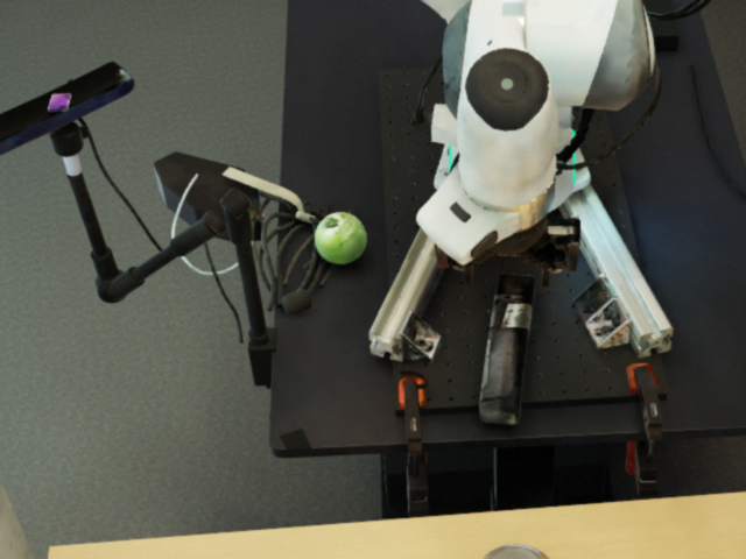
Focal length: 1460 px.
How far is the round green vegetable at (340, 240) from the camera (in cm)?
176.3
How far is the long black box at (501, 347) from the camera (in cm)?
164.7
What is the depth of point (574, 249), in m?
1.410
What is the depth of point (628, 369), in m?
1.621
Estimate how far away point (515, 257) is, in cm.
176.9
